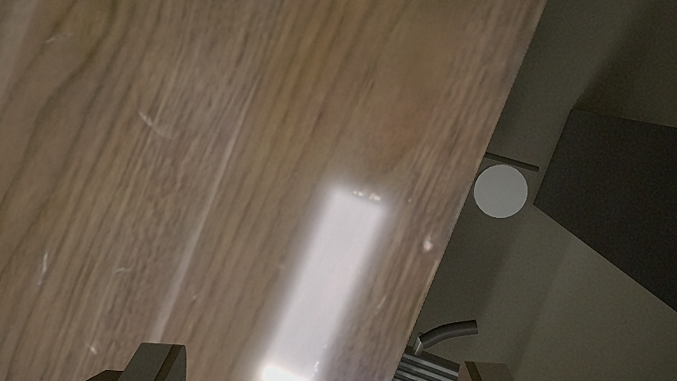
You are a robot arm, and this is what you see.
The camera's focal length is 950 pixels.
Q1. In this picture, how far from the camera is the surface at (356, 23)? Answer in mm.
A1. The camera is 428 mm from the surface at (356, 23).

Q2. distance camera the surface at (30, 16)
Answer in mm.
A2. The camera is 430 mm from the surface at (30, 16).

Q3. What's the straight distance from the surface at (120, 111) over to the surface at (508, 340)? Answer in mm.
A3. Close to 994 mm.

